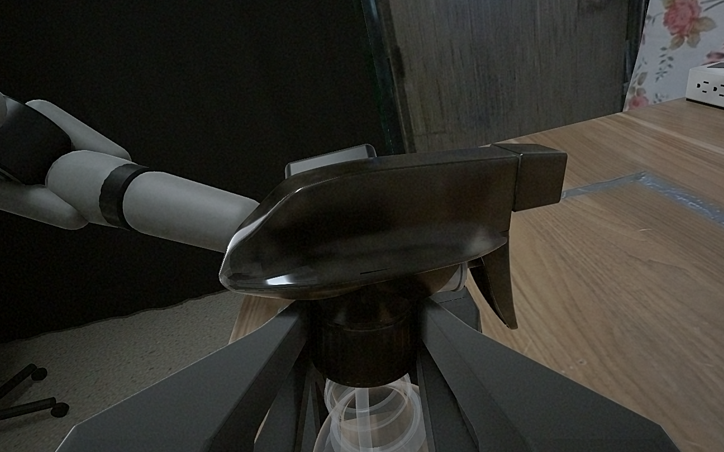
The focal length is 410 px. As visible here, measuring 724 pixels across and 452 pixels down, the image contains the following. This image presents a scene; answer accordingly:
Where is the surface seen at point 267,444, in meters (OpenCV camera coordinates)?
(-0.022, 0.052, 0.097)

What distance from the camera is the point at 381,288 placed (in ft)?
0.327

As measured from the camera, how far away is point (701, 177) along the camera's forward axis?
0.437 metres

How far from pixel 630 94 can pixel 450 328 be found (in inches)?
35.85

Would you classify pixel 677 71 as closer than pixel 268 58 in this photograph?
Yes

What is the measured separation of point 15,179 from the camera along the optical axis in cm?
36.9

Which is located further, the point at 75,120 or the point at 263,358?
the point at 75,120

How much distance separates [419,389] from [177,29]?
1806 millimetres

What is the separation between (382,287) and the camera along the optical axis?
10.0 centimetres

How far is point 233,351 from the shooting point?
76 millimetres

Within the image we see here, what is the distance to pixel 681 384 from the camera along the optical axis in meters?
0.246

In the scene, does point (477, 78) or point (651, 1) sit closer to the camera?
point (651, 1)

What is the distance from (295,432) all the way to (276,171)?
1.812m

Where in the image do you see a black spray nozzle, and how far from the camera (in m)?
(370,272), 0.097 m

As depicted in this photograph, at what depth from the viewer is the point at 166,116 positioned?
1704 millimetres

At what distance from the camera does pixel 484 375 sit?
6.5cm

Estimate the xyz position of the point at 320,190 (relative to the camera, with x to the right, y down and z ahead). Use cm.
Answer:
(-1.0, -0.8, 9.5)

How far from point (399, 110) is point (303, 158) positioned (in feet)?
1.572
